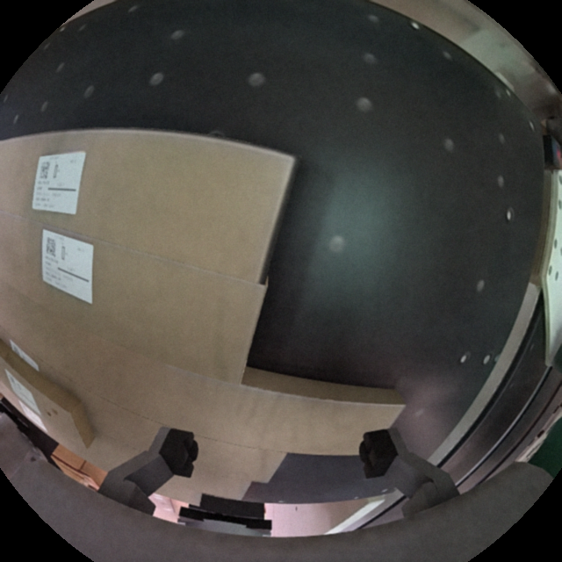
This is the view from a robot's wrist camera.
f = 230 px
Judge whether the tan board strip at pixel (223, 183) lies more than 0.06 metres away from the camera. Write 1 for yes and 0 for no.
Answer: 1
Estimate, in the real 3D scene, the distance from the tan board strip at pixel (223, 183) to the spot at (245, 287). I need it in m.
Answer: 0.055 metres
How far away from the viewer does the long tan board at pixel (200, 399) sit? I need it in m.
Answer: 0.141 metres
Which sits in front relative to the camera, the spot at (245, 287) or the spot at (194, 529)?
Answer: the spot at (194, 529)
Could you estimate how far the spot at (270, 390) is from the camera? I need it in m.
Answer: 0.140 metres
